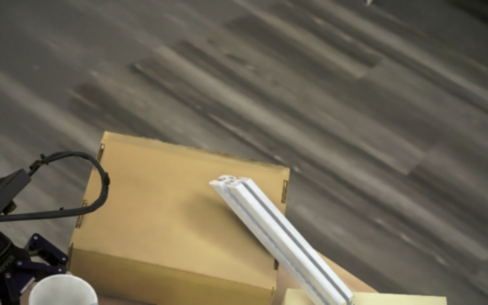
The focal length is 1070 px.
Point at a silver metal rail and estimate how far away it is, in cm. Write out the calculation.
Location: (323, 290)
Edge pixels: (271, 253), (297, 230)
Apparent span = √((297 - 271)² + (253 - 230)²) = 35 px
Real span ≈ 5.2 cm
Distance from the camera = focal length · real span / apparent span = 1070 · 5.2 / 35 = 159.0 cm
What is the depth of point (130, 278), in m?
1.55
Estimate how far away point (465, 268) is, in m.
2.96
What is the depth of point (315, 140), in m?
3.22
